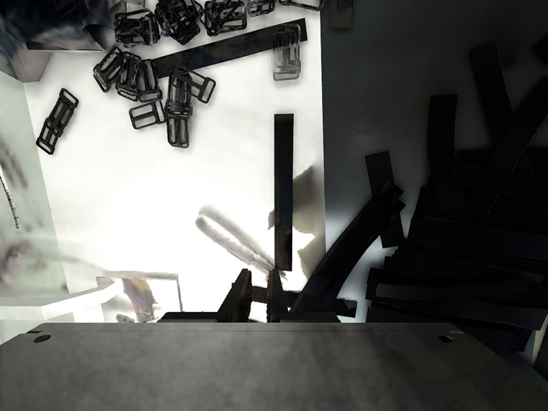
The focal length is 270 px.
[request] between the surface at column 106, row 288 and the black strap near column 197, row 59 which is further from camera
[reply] The surface at column 106, row 288
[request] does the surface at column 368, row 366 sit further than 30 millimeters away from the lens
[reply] Yes
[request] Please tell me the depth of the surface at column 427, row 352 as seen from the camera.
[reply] 77 millimeters
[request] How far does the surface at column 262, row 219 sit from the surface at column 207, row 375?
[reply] 186 millimeters
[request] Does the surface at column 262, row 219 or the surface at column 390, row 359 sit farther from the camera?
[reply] The surface at column 262, row 219
